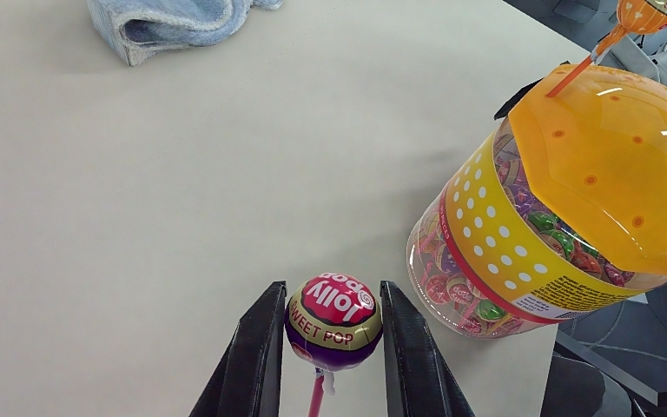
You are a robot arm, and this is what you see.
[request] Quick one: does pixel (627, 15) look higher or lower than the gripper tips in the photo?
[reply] higher
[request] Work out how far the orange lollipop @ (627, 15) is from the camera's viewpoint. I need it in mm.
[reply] 189 mm
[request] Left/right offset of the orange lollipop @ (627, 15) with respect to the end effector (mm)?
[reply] 137 mm to the right
